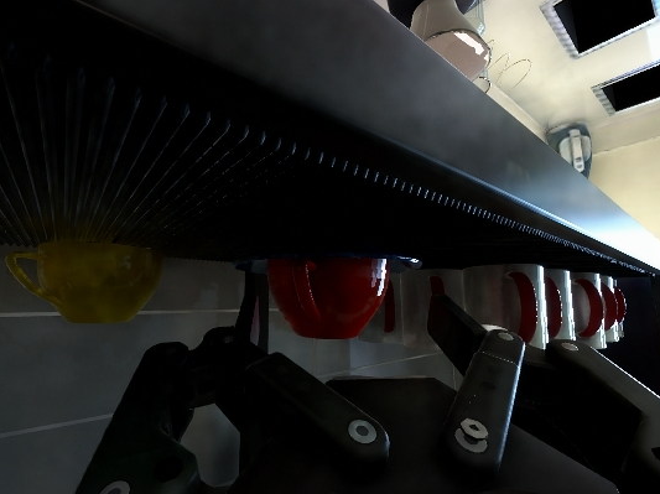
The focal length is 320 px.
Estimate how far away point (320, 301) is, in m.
0.205
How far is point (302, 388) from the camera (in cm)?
8.3
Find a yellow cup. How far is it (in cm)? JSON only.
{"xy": [71, 274], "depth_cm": 22.9}
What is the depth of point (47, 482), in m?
0.292
